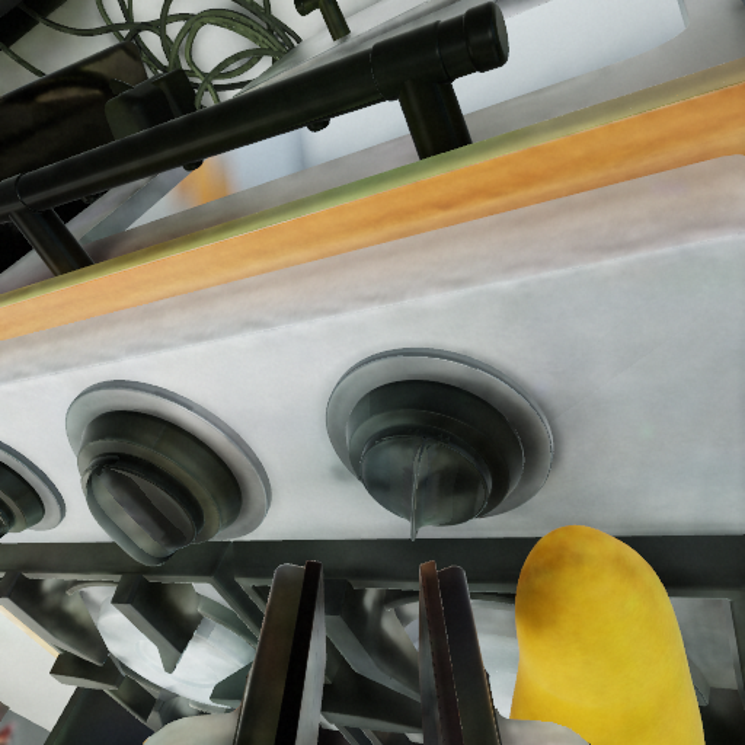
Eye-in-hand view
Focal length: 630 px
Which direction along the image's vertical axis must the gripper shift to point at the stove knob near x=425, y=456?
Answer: up
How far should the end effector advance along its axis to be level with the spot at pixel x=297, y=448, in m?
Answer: 0.055m
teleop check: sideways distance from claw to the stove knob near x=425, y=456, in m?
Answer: 0.010m to the right
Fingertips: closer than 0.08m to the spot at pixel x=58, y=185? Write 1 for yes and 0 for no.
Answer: 0
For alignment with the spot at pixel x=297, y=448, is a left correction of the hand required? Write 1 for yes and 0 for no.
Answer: 1
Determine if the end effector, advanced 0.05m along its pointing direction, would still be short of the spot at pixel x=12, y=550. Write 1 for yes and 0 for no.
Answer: 1
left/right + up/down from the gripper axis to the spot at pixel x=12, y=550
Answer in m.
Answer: 0.138m to the left and 0.079m down
